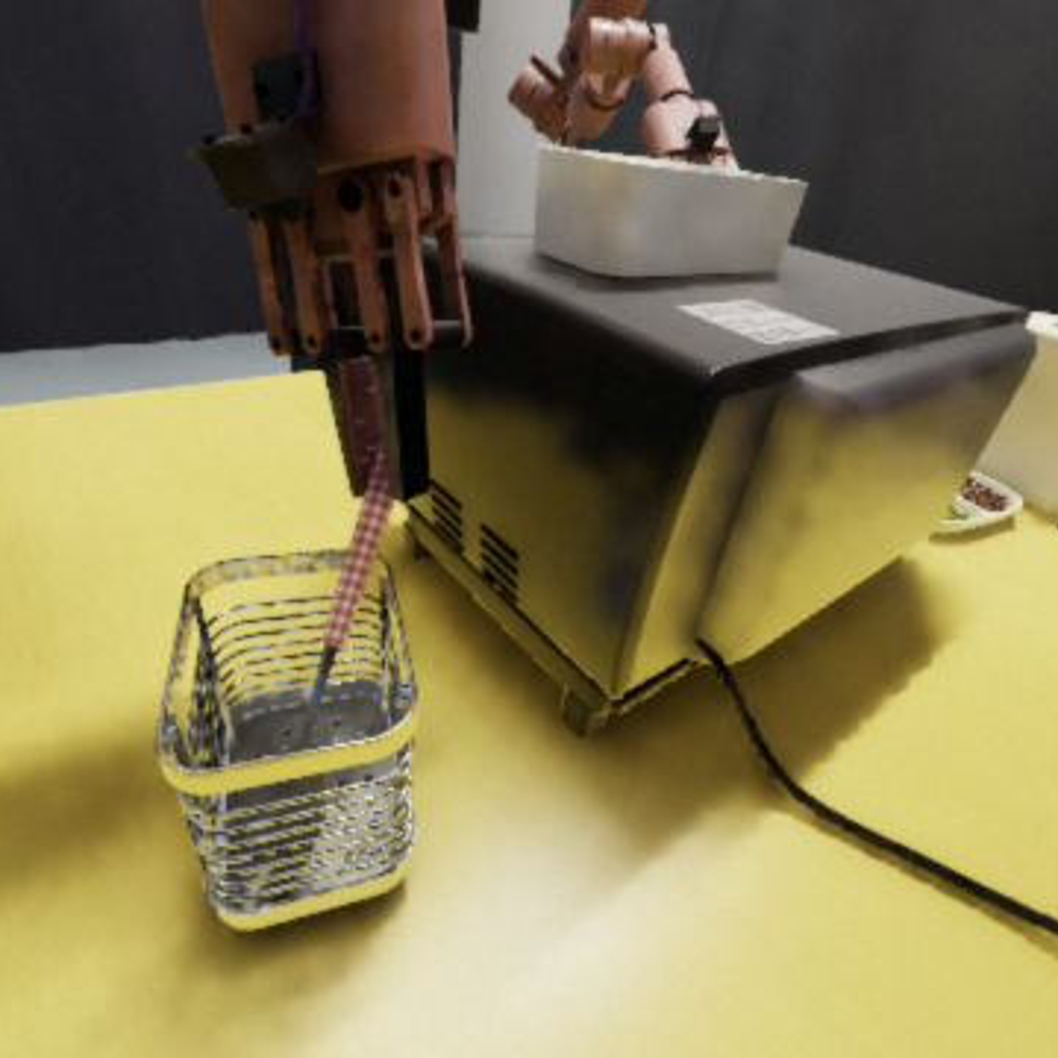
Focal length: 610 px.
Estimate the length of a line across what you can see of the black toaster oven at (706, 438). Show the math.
Physical size ≈ 23.2 cm
Edge pixels: (636, 701), (751, 274)
Size in pixels = √((751 − 636)² + (701 − 274)²) = 442 px
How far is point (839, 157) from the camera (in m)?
1.131
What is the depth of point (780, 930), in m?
0.251
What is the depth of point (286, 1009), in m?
0.208
